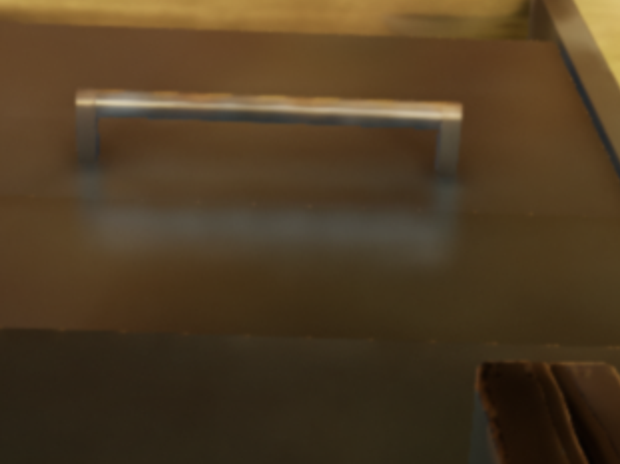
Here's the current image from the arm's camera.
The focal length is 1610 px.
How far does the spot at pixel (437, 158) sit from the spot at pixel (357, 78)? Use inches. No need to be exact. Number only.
5

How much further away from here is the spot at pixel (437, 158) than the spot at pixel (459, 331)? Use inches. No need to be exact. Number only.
5

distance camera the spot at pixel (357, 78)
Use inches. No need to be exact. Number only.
33

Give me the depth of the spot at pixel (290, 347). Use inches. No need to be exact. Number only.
11

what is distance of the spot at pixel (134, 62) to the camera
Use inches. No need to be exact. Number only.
33

